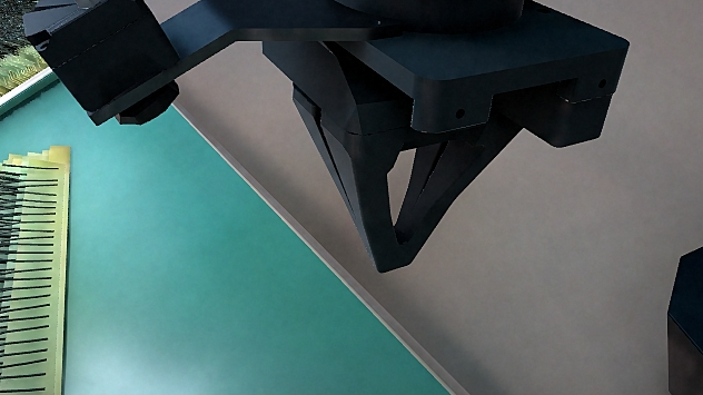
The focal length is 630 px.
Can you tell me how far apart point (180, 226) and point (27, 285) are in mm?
104

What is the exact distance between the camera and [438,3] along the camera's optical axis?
0.157 metres

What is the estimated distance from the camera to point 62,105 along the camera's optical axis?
0.597 metres

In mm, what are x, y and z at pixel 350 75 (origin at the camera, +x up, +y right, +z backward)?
(34, 0, -174)

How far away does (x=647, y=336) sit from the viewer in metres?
1.019

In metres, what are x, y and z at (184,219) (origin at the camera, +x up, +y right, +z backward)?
(-0.015, -0.111, -0.414)

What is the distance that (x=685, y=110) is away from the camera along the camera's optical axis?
1301mm

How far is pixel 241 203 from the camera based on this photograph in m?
0.405

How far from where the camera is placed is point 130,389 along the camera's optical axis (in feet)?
1.092

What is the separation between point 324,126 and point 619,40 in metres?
0.082

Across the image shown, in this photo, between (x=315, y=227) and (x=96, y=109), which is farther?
(x=315, y=227)

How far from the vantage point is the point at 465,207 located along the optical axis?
1.329 m

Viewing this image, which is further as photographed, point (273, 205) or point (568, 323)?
point (568, 323)

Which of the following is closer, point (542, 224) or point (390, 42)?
point (390, 42)

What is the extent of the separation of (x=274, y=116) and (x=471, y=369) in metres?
0.990

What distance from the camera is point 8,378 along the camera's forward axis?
346mm

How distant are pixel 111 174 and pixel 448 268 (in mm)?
858
